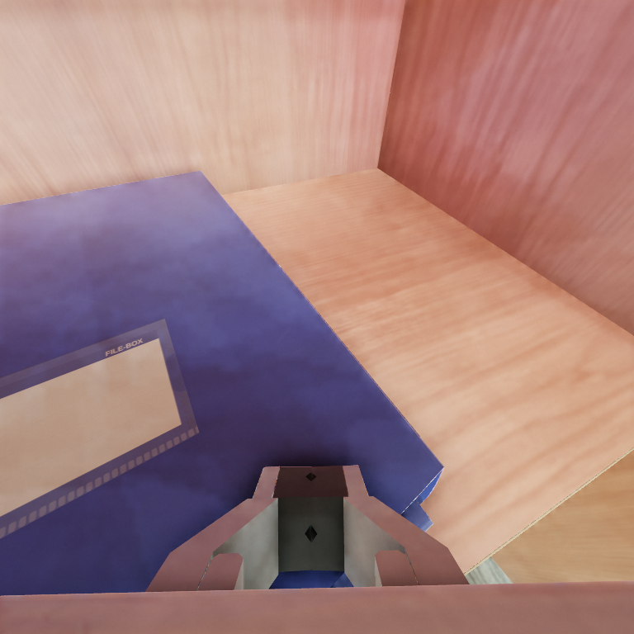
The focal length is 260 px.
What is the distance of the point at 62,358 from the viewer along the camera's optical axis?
0.115m

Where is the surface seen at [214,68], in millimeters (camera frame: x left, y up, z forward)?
(92, 223, 233)

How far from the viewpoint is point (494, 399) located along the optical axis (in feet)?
0.480

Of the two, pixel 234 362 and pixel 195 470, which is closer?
pixel 195 470

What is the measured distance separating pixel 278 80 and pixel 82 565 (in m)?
0.356

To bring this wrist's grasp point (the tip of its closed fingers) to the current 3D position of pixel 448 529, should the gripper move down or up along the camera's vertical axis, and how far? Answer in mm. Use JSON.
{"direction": "down", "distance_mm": 35}

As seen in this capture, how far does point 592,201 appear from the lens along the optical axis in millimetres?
176

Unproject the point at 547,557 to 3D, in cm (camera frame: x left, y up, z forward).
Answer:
(-27.8, -29.0, 31.3)

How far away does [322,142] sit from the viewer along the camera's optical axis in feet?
1.031

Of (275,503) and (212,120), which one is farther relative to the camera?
(212,120)

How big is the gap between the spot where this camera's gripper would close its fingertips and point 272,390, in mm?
38

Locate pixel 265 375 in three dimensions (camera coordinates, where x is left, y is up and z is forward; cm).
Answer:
(2.2, -2.5, 11.2)

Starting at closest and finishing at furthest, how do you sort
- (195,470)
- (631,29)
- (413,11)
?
(195,470), (631,29), (413,11)

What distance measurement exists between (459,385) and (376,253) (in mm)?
133

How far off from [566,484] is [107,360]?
0.216m

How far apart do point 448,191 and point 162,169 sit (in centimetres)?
30.0

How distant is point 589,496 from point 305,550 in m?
0.321

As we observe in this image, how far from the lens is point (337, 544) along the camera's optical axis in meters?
0.064

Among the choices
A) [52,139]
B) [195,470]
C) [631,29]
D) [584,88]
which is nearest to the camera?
[195,470]

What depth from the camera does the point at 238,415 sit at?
3.94 inches

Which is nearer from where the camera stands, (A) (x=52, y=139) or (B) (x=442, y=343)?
(B) (x=442, y=343)

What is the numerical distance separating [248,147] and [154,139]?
0.090m

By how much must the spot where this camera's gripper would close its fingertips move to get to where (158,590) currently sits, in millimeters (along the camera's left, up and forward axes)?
(23, 11, -42)

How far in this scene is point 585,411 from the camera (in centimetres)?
14.2

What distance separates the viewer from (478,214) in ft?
0.827

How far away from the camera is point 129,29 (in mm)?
200

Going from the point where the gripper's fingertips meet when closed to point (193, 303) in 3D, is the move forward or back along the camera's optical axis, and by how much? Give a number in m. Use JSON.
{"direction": "forward", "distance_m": 0.056}
